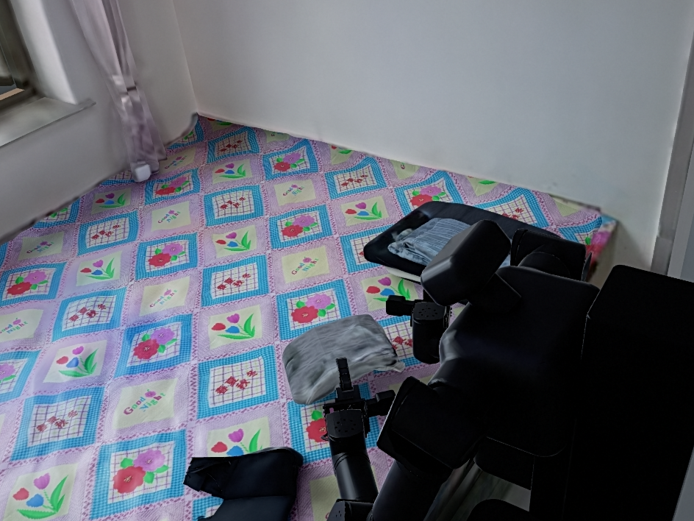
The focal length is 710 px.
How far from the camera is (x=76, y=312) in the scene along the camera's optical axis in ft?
7.58

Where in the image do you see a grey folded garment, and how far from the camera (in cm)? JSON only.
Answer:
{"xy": [317, 371], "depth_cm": 181.7}

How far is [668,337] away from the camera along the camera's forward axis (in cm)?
97.0

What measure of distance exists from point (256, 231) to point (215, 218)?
20.4cm

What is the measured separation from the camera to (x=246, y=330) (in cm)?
215.2

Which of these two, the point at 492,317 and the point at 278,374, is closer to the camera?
the point at 492,317

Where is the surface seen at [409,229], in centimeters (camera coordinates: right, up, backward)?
(19.7, 9.7, -226.2)

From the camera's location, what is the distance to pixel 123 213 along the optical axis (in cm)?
281.0

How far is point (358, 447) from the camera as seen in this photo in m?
1.47

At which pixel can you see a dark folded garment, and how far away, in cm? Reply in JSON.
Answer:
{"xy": [251, 500], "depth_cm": 161.8}

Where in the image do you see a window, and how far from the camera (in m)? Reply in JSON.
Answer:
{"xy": [24, 90], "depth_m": 2.865}

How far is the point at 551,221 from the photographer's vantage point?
7.938ft

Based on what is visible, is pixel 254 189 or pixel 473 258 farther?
pixel 254 189

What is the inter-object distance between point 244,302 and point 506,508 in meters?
0.99

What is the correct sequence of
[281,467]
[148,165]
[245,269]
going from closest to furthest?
1. [281,467]
2. [245,269]
3. [148,165]

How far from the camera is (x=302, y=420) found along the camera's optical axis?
5.973 feet

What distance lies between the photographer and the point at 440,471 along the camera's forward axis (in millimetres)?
1078

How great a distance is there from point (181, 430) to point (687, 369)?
1.29 meters

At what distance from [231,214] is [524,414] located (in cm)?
179.2

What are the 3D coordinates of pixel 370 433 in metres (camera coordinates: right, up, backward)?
(0.059, -0.427, -1.765)
